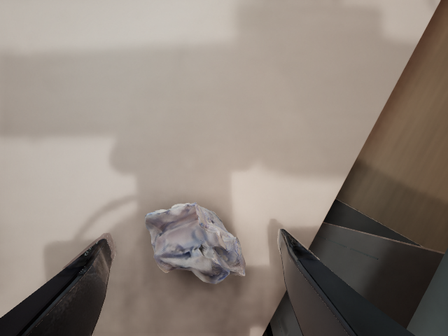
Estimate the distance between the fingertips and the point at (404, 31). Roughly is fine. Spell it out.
seventeen centimetres

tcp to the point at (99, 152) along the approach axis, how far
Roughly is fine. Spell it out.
four centimetres

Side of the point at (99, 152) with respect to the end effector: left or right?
left

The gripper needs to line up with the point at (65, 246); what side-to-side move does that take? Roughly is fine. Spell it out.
left: seven centimetres

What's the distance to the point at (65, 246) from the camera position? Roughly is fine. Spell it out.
twelve centimetres

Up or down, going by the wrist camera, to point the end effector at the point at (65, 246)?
down

